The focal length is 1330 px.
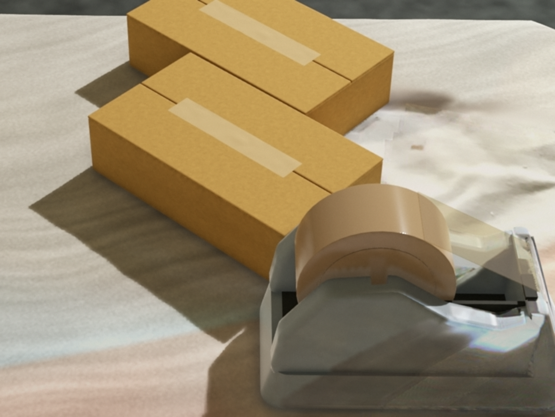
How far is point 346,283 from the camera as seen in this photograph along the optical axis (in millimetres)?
842

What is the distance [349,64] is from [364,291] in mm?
311

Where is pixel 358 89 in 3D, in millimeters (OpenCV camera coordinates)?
(67, -98, 1095)

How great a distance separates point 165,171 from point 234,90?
0.344 feet

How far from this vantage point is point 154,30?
3.698 feet

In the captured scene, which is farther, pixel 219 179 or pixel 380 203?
pixel 219 179

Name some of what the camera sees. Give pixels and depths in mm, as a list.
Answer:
- brown cardboard box (238, 132): 1026 mm

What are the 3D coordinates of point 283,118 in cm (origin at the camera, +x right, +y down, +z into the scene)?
(0.5, -7.0, 104.0)

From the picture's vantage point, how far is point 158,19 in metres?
1.14

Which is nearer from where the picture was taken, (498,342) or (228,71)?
(498,342)

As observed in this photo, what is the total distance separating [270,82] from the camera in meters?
1.07

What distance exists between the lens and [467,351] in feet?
2.85

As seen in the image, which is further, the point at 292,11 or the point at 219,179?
the point at 292,11

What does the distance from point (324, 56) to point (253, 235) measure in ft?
0.68

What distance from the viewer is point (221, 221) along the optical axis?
98.5 centimetres

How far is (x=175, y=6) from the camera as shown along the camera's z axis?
3.781 feet

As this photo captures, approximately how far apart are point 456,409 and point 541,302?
0.10 metres

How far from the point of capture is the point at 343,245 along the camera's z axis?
2.740 ft
